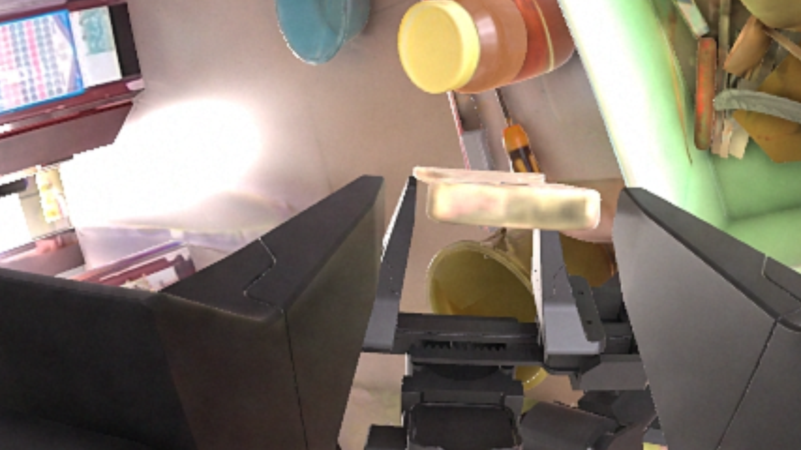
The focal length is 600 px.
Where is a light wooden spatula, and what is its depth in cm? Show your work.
Pixel: (481, 209)
Edges: (427, 195), (600, 204)
Size in pixels = sqrt((600 - 427)^2 + (204 - 195)^2) = 173 px
True size: about 2.4 cm
Distance = focal length * true size / size in pixels = 600 * 2.4 / 173 = 8.3 cm
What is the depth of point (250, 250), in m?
0.070
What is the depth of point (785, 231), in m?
0.387
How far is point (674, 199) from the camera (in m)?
0.422
